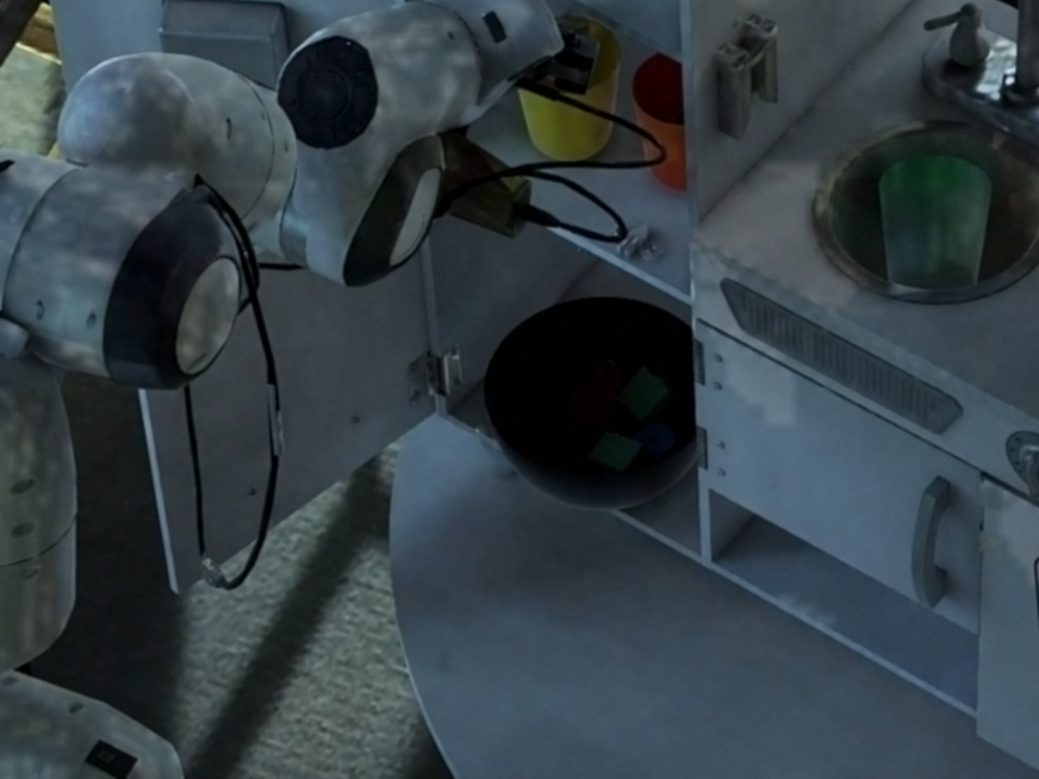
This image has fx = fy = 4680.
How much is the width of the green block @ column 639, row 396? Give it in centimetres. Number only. 4
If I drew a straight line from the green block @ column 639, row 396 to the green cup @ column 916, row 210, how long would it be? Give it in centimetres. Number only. 42
